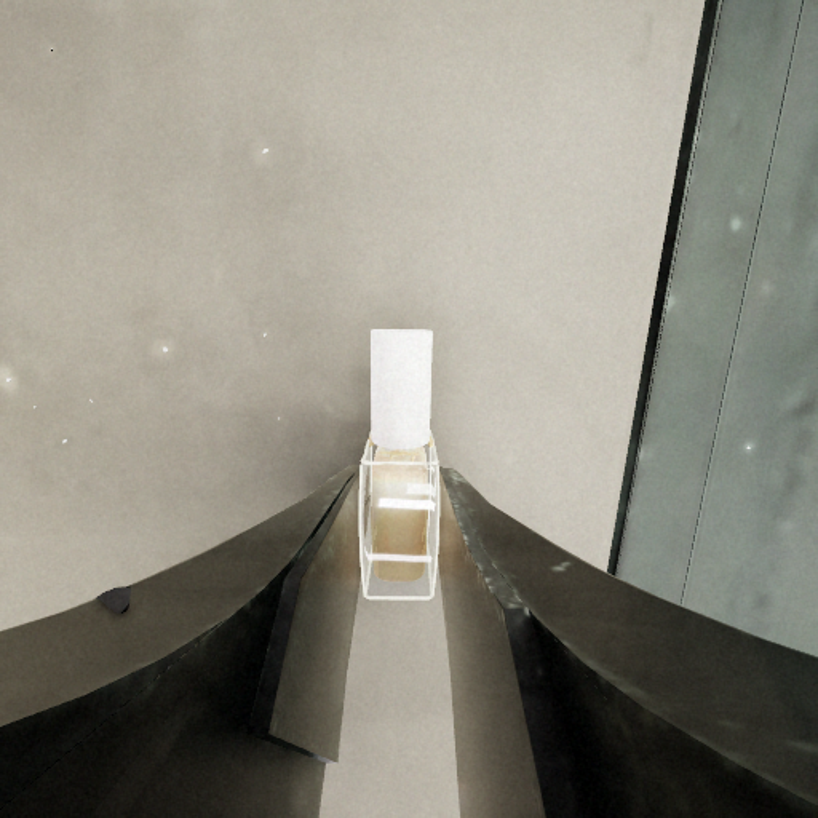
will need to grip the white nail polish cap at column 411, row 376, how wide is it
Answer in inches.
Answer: 0.6
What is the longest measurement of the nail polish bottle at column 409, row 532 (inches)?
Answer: 1.5
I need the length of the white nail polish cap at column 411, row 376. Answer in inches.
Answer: 1.1
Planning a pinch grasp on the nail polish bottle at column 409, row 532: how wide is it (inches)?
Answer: 0.7
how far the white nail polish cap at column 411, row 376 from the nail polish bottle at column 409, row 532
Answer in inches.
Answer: 1.5
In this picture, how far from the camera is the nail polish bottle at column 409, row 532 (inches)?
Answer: 3.4
